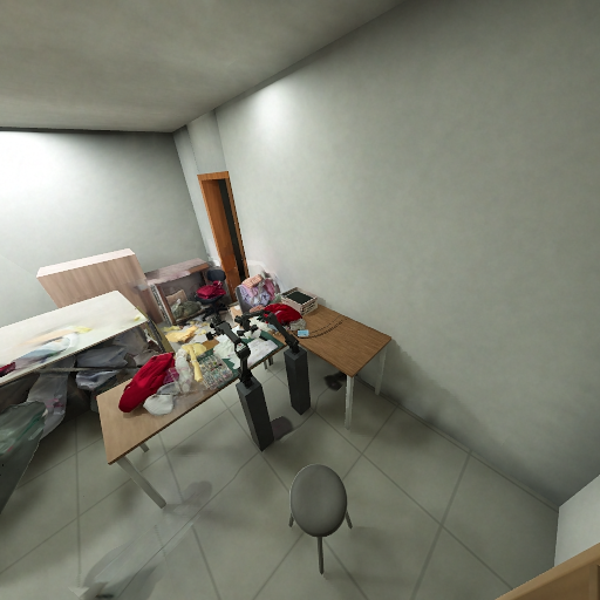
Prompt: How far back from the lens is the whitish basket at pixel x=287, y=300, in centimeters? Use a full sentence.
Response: The whitish basket at pixel x=287, y=300 has a depth from the camera of 243 centimeters.

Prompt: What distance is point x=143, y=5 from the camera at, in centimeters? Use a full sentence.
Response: The distance from the camera to point x=143, y=5 comes out to 99 centimeters.

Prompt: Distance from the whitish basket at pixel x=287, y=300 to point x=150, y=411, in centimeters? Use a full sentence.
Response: The real-world distance between point x=150, y=411 and the whitish basket at pixel x=287, y=300 is approximately 147 centimeters.

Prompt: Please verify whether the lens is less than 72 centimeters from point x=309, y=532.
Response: Nope.

